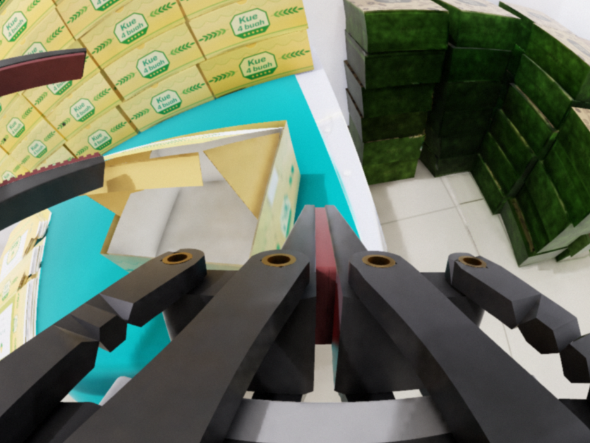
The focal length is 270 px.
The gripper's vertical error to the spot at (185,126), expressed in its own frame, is 8.7 centimetres up.
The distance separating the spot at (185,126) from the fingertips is 32.8 centimetres.
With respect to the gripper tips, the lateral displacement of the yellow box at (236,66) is 11.1 centimetres left.
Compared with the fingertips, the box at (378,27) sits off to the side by 8.9 centimetres right.
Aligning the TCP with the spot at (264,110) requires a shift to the left.
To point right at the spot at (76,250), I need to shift 33.3 centimetres left and 6.4 centimetres down.
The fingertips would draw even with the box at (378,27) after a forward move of 25.9 centimetres.
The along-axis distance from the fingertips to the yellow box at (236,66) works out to 26.0 centimetres.
